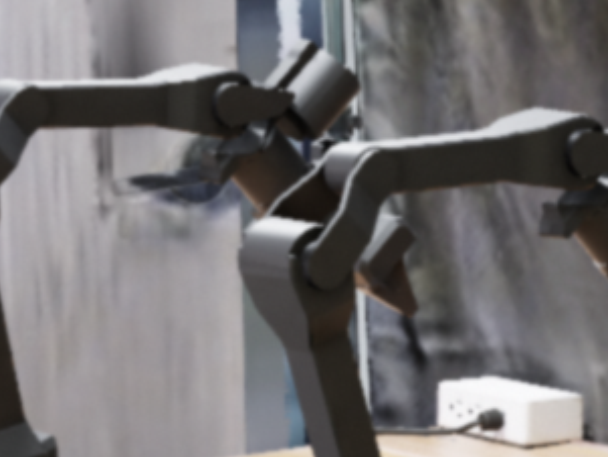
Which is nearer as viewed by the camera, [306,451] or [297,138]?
[297,138]

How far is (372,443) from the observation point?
4.143 m

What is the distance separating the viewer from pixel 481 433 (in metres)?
5.360

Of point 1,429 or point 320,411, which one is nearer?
point 320,411

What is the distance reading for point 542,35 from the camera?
5326mm

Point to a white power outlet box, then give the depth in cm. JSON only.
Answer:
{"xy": [560, 419], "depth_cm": 532.6}

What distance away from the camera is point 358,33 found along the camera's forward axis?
5.519m

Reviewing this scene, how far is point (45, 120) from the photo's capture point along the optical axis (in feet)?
14.897

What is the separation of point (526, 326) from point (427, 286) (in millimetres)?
144

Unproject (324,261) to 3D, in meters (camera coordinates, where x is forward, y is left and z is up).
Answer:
(4.072, -0.015, -0.024)

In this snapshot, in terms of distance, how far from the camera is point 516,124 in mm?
4216

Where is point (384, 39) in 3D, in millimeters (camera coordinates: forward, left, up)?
(5506, -79, 184)

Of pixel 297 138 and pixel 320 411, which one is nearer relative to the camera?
pixel 320 411

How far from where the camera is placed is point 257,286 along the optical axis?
4.110 meters

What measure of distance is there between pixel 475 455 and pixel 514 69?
1.227ft

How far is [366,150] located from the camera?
4113 mm

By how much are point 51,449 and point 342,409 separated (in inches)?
19.65

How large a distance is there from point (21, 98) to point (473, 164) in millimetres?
499
